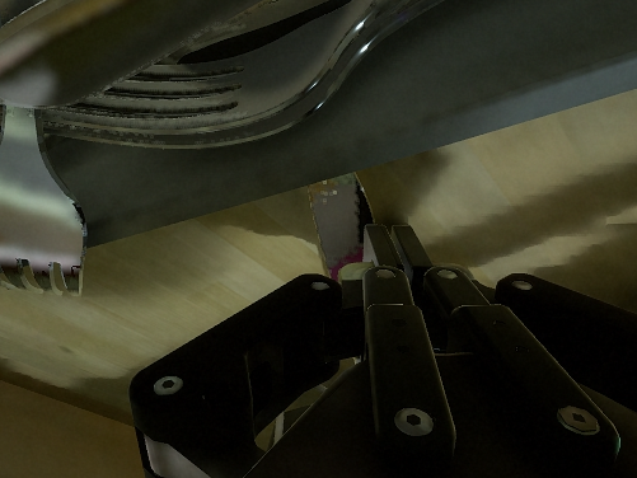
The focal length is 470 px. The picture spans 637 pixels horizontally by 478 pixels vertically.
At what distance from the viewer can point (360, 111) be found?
3.66 inches

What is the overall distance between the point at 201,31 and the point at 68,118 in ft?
0.12

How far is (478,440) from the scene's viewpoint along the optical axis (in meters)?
0.08

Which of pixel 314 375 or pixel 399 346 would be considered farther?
pixel 314 375

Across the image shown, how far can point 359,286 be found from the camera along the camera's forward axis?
0.13 metres

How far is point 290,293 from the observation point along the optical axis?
11.7 centimetres

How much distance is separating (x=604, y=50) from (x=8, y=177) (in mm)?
113

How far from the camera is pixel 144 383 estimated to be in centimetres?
8.6

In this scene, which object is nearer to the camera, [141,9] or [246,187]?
[141,9]

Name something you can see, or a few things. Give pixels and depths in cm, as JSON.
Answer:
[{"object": "silver fork", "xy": [31, 209], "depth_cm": 10.0}]

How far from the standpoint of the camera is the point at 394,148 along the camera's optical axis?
89mm

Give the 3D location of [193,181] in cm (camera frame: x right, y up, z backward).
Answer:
(-2.8, 1.3, -10.3)

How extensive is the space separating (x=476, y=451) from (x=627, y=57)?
2.61 inches

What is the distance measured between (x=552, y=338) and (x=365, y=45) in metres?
0.09

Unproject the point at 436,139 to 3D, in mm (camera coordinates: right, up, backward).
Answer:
(22, 18, -87)

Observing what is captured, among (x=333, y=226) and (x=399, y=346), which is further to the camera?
(x=333, y=226)

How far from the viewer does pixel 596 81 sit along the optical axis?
0.08 m

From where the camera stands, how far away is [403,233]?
161mm
